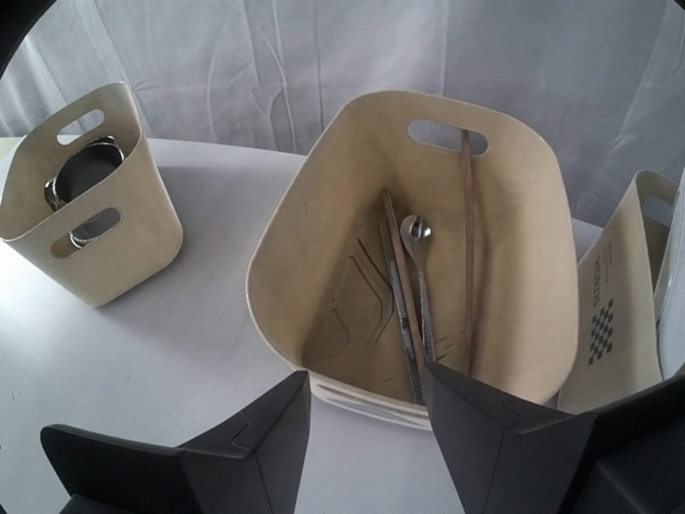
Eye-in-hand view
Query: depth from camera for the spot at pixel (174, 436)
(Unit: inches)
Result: 10 in.
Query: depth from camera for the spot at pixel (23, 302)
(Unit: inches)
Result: 12 in.
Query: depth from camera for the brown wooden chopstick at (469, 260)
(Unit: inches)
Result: 11 in.
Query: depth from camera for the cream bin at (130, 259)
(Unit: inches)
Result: 12 in.
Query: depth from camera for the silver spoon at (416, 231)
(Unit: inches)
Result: 14 in.
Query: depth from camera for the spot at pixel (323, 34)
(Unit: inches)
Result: 14 in.
